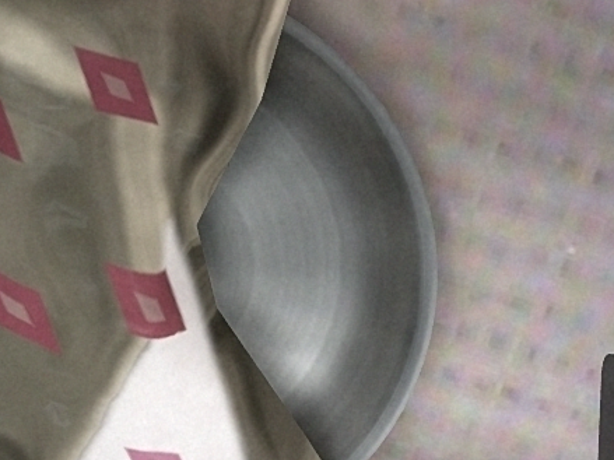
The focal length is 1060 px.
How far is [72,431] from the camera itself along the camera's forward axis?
0.733ft

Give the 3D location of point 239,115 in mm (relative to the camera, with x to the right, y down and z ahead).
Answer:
(-14, -25, 226)

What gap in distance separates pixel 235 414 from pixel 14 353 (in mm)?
49

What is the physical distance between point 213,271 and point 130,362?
45mm

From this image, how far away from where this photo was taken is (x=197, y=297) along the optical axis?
0.230 meters

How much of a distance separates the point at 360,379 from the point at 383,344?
1.1cm

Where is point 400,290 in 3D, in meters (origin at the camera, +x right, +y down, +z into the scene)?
(0.022, 0.014, 0.248)

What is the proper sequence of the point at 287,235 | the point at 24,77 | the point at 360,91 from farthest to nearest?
1. the point at 287,235
2. the point at 360,91
3. the point at 24,77

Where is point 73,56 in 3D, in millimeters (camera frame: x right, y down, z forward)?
(-47, -35, 210)

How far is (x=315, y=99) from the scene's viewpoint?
0.240m

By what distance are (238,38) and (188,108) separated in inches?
0.72

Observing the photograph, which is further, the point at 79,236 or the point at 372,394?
the point at 372,394

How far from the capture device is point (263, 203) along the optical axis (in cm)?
25.2

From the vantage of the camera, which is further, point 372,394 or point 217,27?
point 372,394

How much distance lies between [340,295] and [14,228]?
0.266 feet

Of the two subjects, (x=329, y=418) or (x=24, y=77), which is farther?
(x=329, y=418)

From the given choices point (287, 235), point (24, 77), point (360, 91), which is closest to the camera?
point (24, 77)

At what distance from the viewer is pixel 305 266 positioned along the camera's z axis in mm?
256

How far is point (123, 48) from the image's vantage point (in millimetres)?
214

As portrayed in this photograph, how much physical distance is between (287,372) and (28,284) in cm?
7.4

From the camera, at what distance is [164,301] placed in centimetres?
21.6

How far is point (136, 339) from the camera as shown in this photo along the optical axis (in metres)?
0.213

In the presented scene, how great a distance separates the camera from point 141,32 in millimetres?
216
